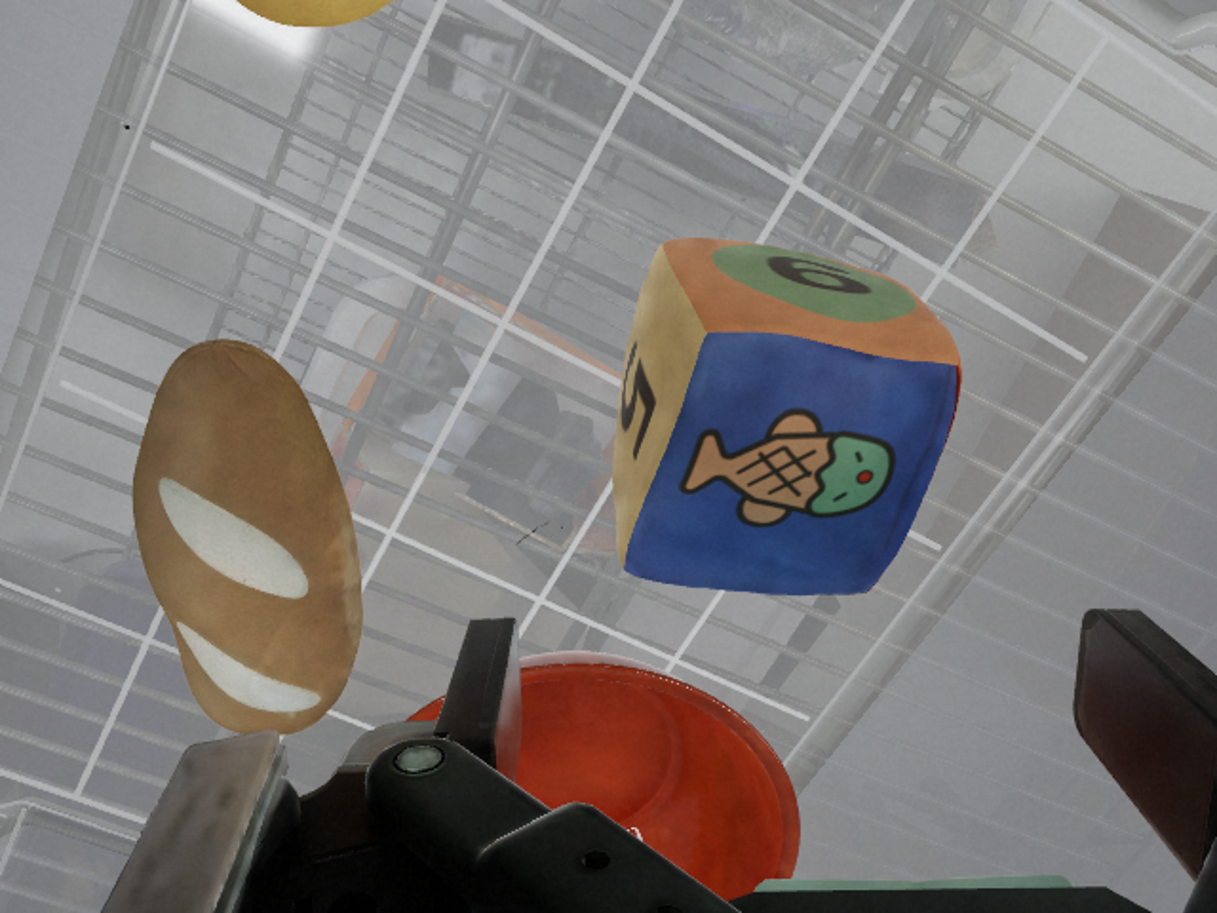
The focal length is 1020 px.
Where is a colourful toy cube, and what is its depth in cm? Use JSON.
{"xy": [812, 482], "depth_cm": 26.6}
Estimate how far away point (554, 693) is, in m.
0.390
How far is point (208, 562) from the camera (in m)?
0.299
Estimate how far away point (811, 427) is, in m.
0.257
